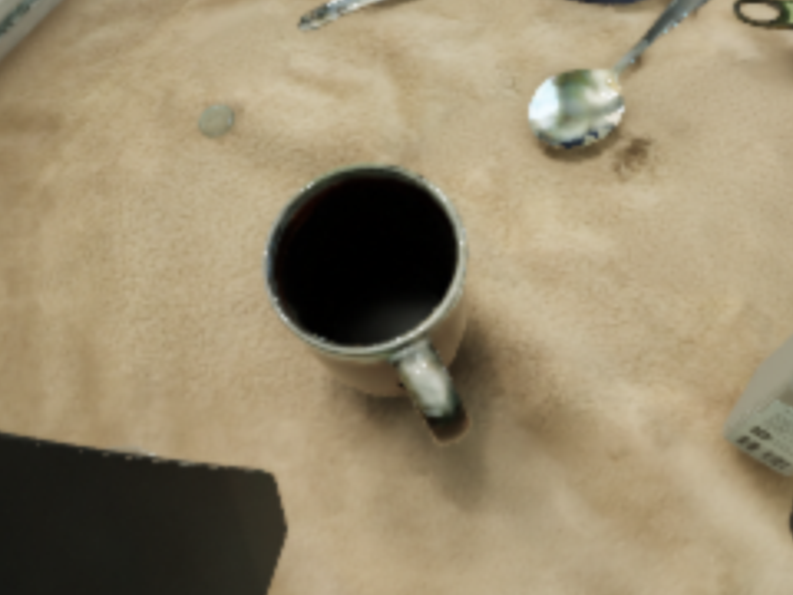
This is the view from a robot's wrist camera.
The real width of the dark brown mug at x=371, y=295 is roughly 6.8cm.
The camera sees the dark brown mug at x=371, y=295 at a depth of 33.0cm.
